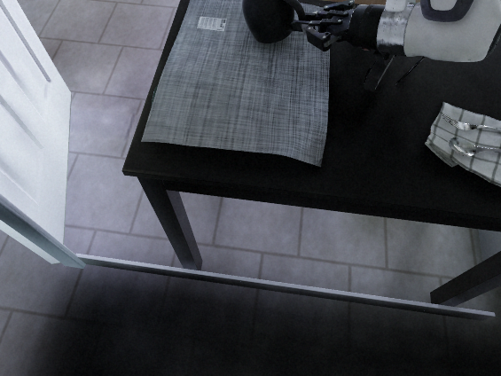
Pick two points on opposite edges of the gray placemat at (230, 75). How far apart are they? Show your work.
Real size ≈ 33.4 cm
Endpoints: (164, 66), (328, 89)
Size in pixels = √((328 − 164)² + (89 − 66)²) = 166 px
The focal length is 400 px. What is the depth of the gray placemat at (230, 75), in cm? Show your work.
Depth = focal length × real size / size in pixels = 400 × 33.4 / 166 = 80.5 cm
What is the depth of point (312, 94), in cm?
78.3
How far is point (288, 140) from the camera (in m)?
0.710
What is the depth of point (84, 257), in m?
1.307
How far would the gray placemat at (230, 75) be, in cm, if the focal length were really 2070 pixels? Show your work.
Depth = focal length × real size / size in pixels = 2070 × 33.4 / 166 = 416.5 cm
